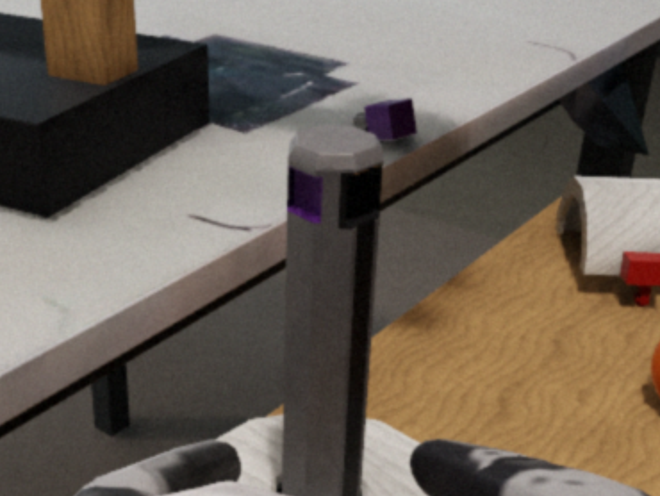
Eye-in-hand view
Measured point to point, point (286,25) and the curved white cover seen at (650,229) are 283 mm apart.
The camera depth at the curved white cover seen at (650,229) is 542 mm.
Comparing the purple cube-headed peg seen at (396,115) with the dark grey octagonal rod seen at (320,462), the nearer to the camera is the dark grey octagonal rod.
The real-world distance between the purple cube-headed peg seen at (396,115) and the dark grey octagonal rod seen at (320,462) is approximately 288 mm.
